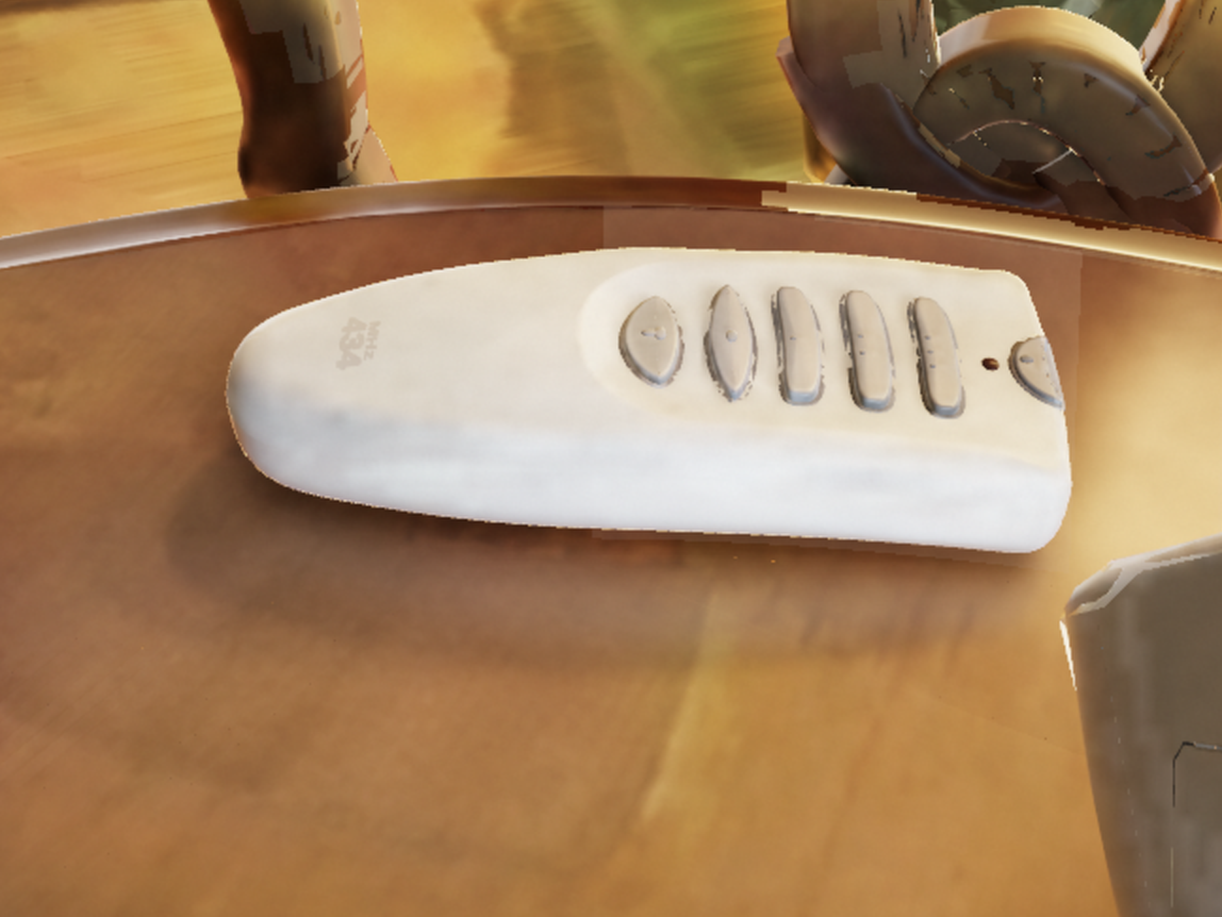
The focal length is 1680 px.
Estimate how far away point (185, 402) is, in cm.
28.9
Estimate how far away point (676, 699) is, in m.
0.246
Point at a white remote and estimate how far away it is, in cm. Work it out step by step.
Pixel: (621, 336)
Edge pixels: (230, 363), (1065, 411)
Size in pixels = √((1065 - 230)² + (411 - 363)²) = 836 px
Real size ≈ 12.9 cm
Distance = focal length × real size / size in pixels = 1680 × 12.9 / 836 = 25.9 cm
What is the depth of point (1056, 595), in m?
0.257
